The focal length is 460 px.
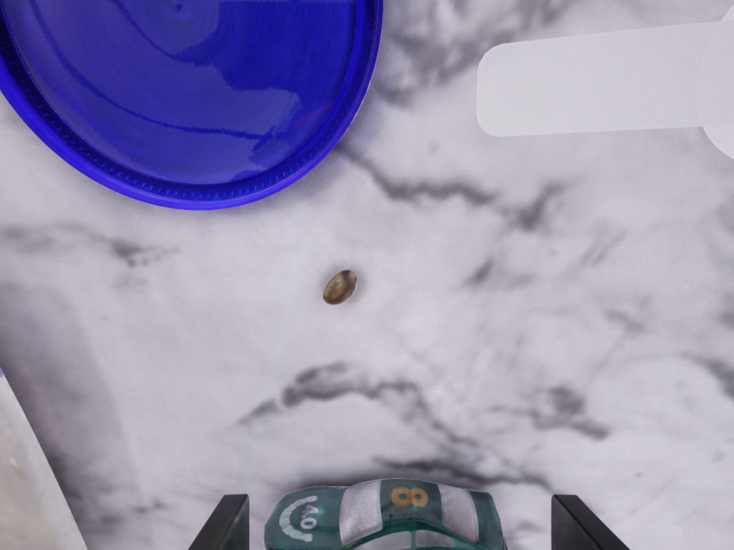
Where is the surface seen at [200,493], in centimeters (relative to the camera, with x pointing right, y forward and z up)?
(-5.6, 15.5, -7.4)

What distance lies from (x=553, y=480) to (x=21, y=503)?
0.16 m

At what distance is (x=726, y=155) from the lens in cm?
11.1

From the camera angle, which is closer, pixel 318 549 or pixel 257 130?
pixel 257 130

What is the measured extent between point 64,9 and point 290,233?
68mm

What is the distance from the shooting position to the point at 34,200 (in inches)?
4.63

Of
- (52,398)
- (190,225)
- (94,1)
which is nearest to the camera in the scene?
(94,1)

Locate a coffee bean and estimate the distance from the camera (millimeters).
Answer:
(335,296), 121 millimeters

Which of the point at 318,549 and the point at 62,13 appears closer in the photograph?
the point at 62,13

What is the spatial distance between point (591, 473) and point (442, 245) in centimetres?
9.5

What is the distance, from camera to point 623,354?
13.3cm

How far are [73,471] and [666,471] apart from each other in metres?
0.20

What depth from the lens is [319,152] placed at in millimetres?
110

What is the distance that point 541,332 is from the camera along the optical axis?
0.13 meters

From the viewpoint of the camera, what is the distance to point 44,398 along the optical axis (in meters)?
0.14

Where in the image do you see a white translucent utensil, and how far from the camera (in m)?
(703, 94), 0.076 m

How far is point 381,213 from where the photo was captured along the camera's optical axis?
4.64 inches

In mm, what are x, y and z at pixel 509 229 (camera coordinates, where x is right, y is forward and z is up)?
(37, 119, 12)

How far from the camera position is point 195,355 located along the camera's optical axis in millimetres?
134
